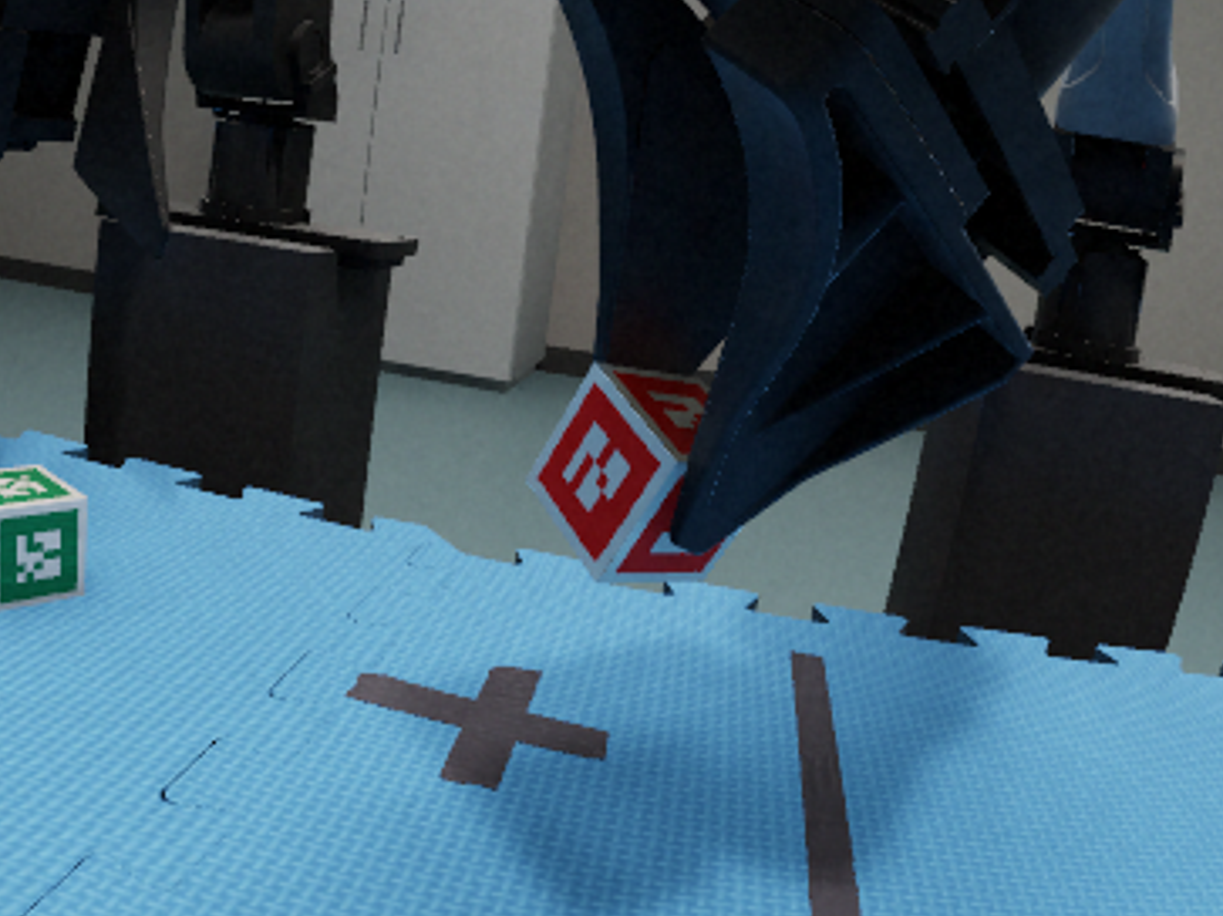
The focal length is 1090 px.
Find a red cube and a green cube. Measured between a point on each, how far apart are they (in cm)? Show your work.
Red cube: pixel (631, 466), depth ≈ 21.3 cm
Green cube: pixel (18, 520), depth ≈ 28.7 cm
Offset in the image plane ≈ 16.5 cm
Depth offset = 28.7 − 21.3 = 7.4 cm
Distance = √(offset in the image plane² + depth offset²) = √(16.5² + 7.4²) = 18.1 cm
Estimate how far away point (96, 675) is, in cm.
26.2
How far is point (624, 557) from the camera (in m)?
0.215
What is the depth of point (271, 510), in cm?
41.2
